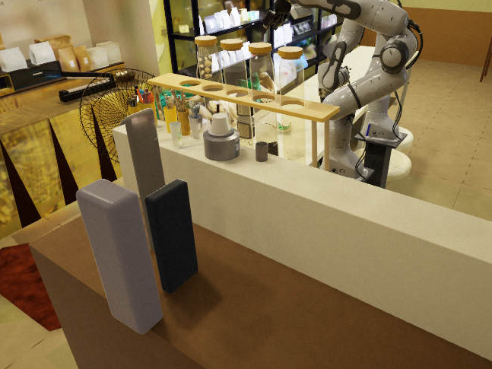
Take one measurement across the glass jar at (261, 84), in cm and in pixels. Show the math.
True size: about 18.6 cm
Edges: (260, 53), (263, 102)
Size in pixels = sqrt((263 - 260)^2 + (102 - 53)^2) = 49 px
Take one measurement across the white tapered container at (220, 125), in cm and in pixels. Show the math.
True size: about 8.7 cm
Edges: (220, 112), (220, 134)
Size in pixels = 134 - 112 = 22 px
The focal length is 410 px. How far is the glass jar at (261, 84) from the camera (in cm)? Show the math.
Distance from the camera = focal length * true size / size in pixels = 410 * 18.6 / 49 = 155.6 cm
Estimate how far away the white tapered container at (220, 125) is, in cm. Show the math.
Distance from the camera = focal length * true size / size in pixels = 410 * 8.7 / 22 = 162.1 cm
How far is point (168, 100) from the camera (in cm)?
172.8
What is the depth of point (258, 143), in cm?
155.5
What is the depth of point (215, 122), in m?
1.522
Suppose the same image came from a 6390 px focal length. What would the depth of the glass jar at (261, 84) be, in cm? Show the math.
Distance from the camera = focal length * true size / size in pixels = 6390 * 18.6 / 49 = 2425.6 cm
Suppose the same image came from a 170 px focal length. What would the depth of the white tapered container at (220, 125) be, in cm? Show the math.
Distance from the camera = focal length * true size / size in pixels = 170 * 8.7 / 22 = 67.2 cm
